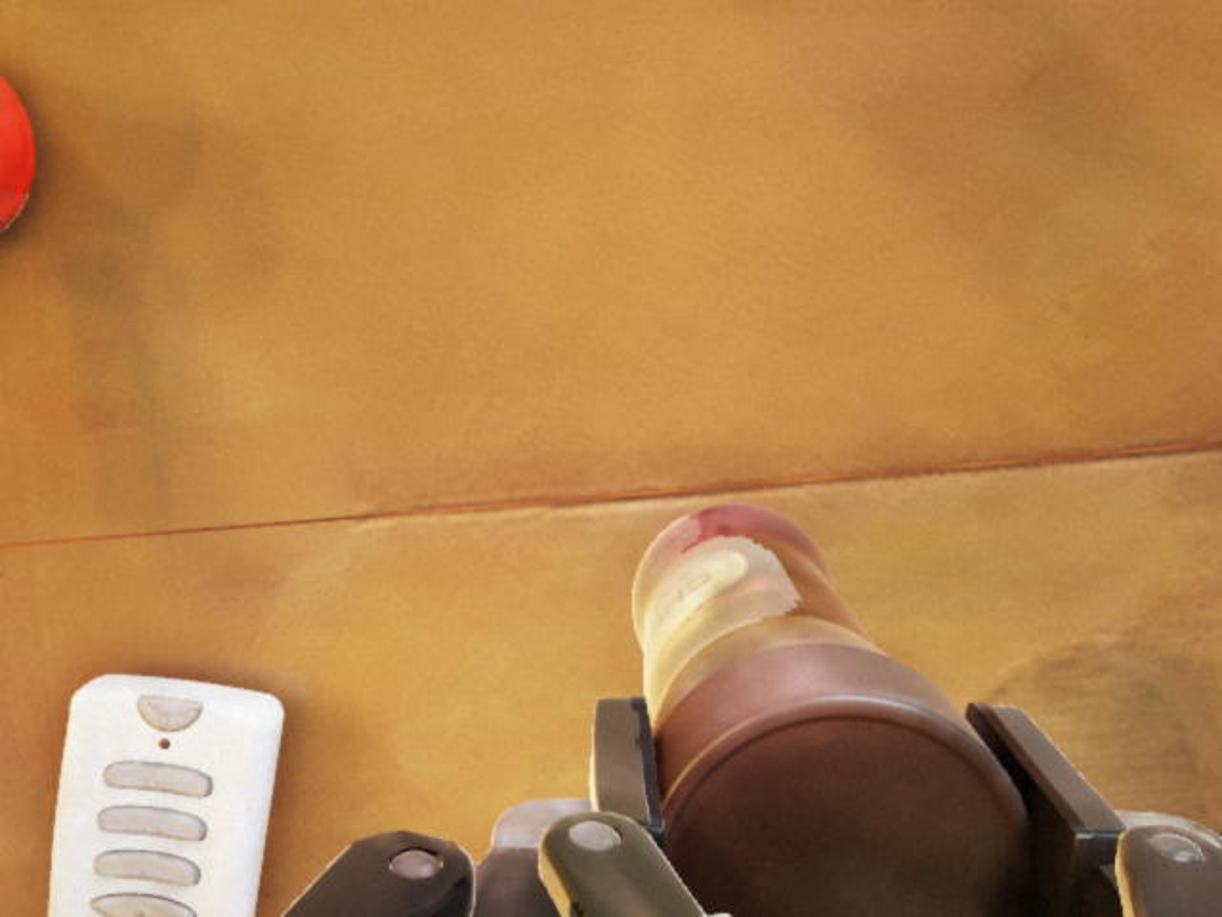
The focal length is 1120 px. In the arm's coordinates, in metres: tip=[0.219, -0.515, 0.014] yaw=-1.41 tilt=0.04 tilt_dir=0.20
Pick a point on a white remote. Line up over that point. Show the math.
White remote: pixel (132, 793)
Spot straight below the gripper: (727, 594)
Offset right in the picture ~ -0.141 m
Offset up in the picture ~ -0.058 m
Picture right, in the arm's axes = (cos(yaw), sin(yaw)) = (cos(-1.41), sin(-1.41)) = (0.160, -0.987)
Picture up, in the arm's axes = (-sin(yaw), cos(yaw)) = (0.987, 0.160)
Move = offset right * picture right + offset up * picture up = -0.141 * (0.160, -0.987) + (-0.058) * (0.987, 0.160) = (-0.080, 0.130) m
Target = tip + move = (0.219, -0.515) + (-0.080, 0.130) = (0.139, -0.385) m
Length of the move = sqrt((-0.080)**2 + 0.130**2) = 0.153 m
Already lined up (within 0.02 m)? 0.153 >= 0.02, so no
